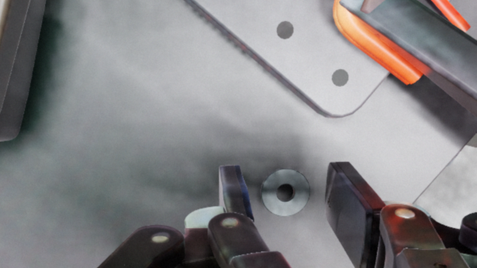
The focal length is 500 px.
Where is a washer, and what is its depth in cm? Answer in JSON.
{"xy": [301, 185], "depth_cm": 19.1}
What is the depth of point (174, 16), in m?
0.18
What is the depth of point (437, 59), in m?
0.15
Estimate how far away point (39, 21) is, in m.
0.17
